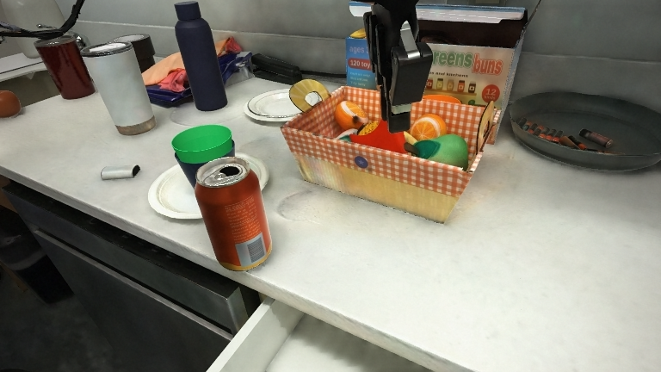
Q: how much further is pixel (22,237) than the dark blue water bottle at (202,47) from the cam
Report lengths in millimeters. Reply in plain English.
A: Pixel (22,237) is more remote from the camera than the dark blue water bottle at (202,47) by 532 mm.
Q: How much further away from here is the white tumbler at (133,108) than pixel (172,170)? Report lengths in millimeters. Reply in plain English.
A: Depth-wise, the white tumbler at (133,108) exceeds pixel (172,170) by 122 mm.
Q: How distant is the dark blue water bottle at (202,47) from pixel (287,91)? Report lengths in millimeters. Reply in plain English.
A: The segment joining pixel (287,91) and the dark blue water bottle at (202,47) has a length of 201 mm.
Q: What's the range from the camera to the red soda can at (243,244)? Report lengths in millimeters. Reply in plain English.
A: The distance from the camera to the red soda can at (243,244) comes out to 386 mm.
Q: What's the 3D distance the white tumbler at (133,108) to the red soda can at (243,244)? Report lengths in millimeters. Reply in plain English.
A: Taking depth into account, the white tumbler at (133,108) and the red soda can at (243,244) are 481 mm apart.
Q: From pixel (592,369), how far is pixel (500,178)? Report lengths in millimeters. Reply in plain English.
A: The distance separating pixel (592,369) and pixel (500,178) is roughly 289 mm.
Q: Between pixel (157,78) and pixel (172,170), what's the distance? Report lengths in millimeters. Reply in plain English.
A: The 3D distance between pixel (157,78) and pixel (172,170) comes to 483 mm.
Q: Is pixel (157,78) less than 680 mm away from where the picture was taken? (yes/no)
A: no
